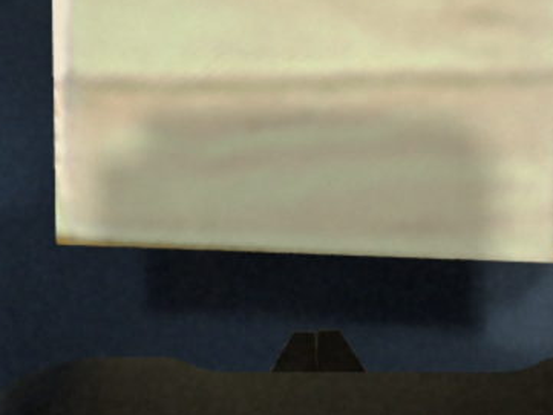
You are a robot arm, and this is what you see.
How far does the camera sit from the point at (474,51)? Tell me briefly. Answer: Looks like 0.140 m.
How far does the camera sit from the point at (394,97)? Tell me briefly. Answer: Looks like 0.145 m.
How far does the camera sit from the point at (232,161)? Tell me briefly. Answer: Looks like 0.154 m.
How far does the camera sit from the point at (480,160)? Tell me briefly. Answer: Looks like 0.142 m.
How far does the camera sit from the point at (544,13)? Tell me briefly. Answer: Looks like 0.136 m.
How far does the camera sit from the point at (541,49)? Tell me briefly. Answer: Looks like 0.137 m.
Estimate the camera's range to the point at (339,28). Tell me briefly. Answer: Somewhere near 0.146 m.
